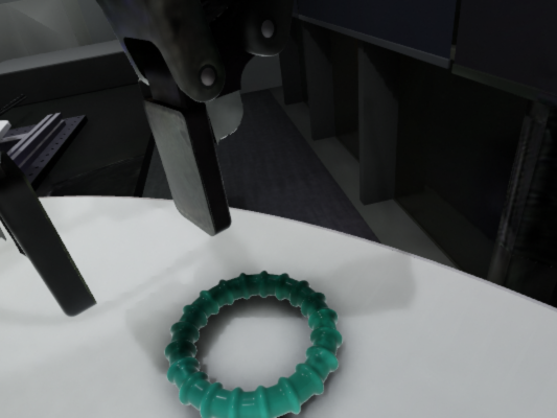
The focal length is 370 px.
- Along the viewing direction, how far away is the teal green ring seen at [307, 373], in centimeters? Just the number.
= 11.7
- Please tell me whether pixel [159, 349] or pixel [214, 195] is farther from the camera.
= pixel [159, 349]
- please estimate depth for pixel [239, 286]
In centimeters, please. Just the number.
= 15.5
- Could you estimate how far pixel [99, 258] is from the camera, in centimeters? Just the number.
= 19.8
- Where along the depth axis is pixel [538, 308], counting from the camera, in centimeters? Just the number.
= 14.1
